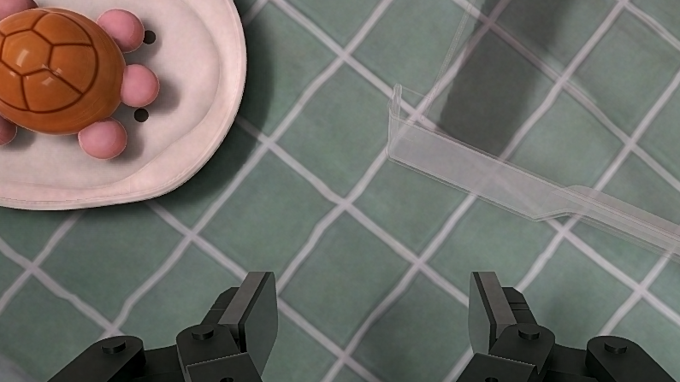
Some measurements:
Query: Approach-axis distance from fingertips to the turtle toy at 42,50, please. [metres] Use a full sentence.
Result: The forward distance from the fingertips along the approach axis to the turtle toy at 42,50 is 0.050 m.
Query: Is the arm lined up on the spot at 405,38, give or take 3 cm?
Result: No
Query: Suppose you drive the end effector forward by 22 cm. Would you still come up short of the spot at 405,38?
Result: No
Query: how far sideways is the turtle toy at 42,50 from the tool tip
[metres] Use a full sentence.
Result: The sideways correction needed to align the end effector with the turtle toy at 42,50 is 0.113 m to the left.
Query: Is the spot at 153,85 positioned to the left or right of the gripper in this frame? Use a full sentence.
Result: In this image, the spot at 153,85 sits on the gripper's left.
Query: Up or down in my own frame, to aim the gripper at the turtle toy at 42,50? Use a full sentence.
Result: In the gripper frame, the vertical direction toward the turtle toy at 42,50 is up.
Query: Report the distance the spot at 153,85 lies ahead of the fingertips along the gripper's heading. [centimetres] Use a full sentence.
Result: The gripper's remaining advance to be level with the spot at 153,85 is 6.9 cm.
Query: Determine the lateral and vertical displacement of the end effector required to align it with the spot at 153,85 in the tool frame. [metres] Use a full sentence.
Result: To line the gripper up with the spot at 153,85 in its own frame, it should move 0.084 m to the left and 0.058 m up.
